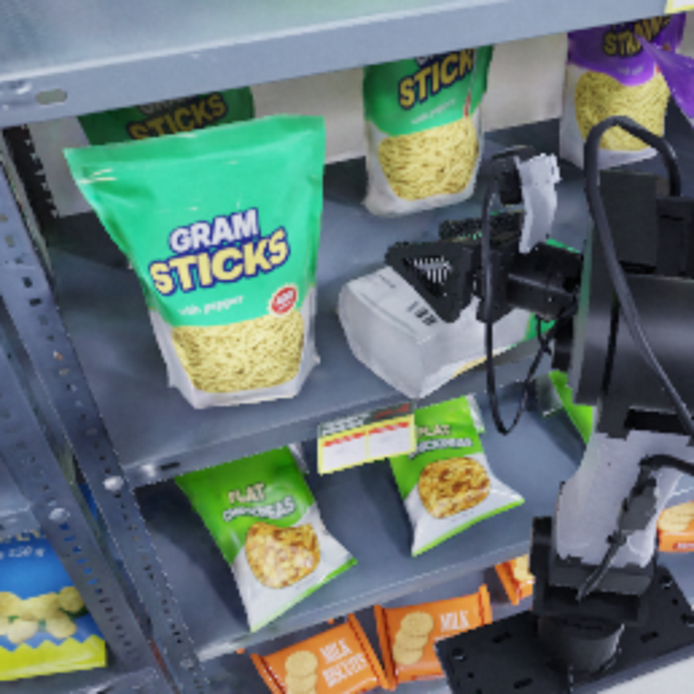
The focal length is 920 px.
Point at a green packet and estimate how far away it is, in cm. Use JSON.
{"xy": [240, 267], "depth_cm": 77.1}
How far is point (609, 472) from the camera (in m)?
0.494
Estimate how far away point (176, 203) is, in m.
0.715
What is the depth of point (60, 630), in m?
1.110
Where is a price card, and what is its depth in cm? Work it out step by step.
Pixel: (394, 429)
Edge pixels: (317, 448), (413, 425)
Apparent size = √((413 − 317)² + (448 − 425)²) = 99 px
Actual size ≈ 10.1 cm
Distance from the camera = focal length × actual size ÷ apparent size = 920 × 10.1 ÷ 99 = 93.9 cm
